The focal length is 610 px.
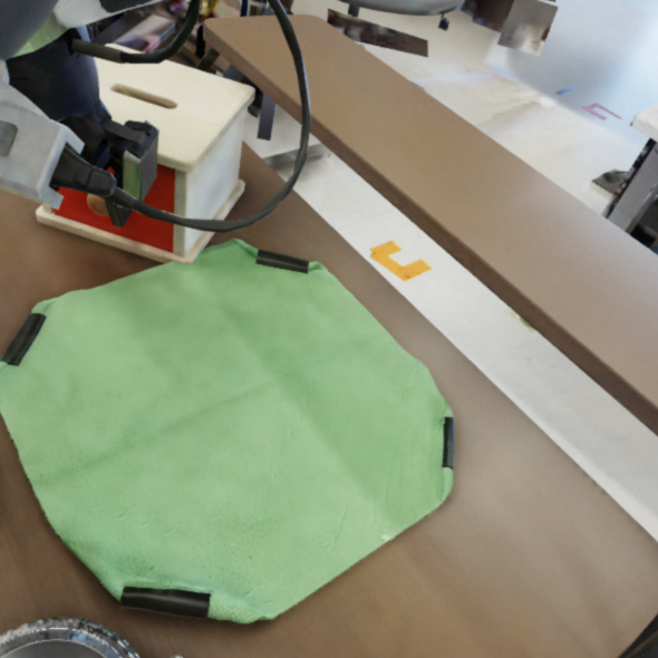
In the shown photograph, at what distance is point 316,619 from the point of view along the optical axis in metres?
0.358

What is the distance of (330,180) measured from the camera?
199.9cm

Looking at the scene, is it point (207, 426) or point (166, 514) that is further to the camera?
point (207, 426)

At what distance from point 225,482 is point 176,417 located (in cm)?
6.1

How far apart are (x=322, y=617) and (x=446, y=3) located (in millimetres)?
1917

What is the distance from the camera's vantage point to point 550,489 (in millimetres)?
457

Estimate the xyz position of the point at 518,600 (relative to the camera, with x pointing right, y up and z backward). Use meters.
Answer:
(0.121, -0.174, -0.392)

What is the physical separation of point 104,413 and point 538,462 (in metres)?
0.325

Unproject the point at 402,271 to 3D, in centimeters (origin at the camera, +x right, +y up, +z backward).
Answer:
(20.9, 16.4, -174.4)

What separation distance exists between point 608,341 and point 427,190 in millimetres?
173

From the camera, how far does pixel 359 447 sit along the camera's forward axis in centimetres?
44.6

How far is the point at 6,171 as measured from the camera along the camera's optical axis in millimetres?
281

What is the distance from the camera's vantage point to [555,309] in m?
0.396

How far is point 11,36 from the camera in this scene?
208 millimetres

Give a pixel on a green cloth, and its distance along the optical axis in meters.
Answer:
[251, 462], 0.418 meters

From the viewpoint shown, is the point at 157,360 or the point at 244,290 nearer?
the point at 157,360

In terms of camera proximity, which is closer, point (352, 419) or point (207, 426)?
point (207, 426)

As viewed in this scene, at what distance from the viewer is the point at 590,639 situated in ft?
1.260
